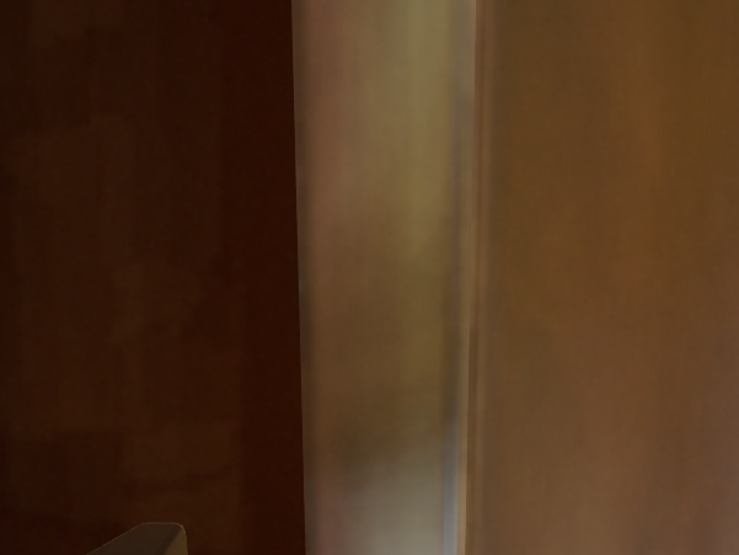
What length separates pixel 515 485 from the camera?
0.360 ft

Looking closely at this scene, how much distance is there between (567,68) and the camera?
0.354ft

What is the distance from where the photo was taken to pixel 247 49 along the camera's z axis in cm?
30.5

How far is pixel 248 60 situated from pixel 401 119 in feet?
0.719

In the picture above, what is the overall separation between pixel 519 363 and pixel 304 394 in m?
0.021

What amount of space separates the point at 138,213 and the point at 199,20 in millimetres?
63

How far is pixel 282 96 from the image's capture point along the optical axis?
0.303 meters

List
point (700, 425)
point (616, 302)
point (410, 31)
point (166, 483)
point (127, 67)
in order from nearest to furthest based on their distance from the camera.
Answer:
point (410, 31) < point (616, 302) < point (700, 425) < point (127, 67) < point (166, 483)

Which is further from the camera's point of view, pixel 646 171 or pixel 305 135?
pixel 646 171

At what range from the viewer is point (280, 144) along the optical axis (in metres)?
0.307

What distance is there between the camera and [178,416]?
1.142ft

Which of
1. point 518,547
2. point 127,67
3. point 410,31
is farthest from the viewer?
point 127,67

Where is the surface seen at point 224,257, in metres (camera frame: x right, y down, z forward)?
(-0.042, -0.006, 0.325)

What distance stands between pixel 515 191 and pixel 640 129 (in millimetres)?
40

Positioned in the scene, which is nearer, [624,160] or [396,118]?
[396,118]

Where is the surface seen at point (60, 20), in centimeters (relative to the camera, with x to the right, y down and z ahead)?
(-9.2, -7.7, 33.4)

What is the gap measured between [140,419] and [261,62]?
0.125 metres

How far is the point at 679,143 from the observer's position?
15.2cm

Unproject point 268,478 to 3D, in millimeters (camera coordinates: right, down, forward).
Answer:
(-31, 61, 336)

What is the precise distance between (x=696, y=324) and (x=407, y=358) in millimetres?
93

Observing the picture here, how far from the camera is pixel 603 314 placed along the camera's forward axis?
130mm

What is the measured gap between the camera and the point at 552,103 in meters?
0.106

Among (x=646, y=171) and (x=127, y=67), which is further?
(x=127, y=67)
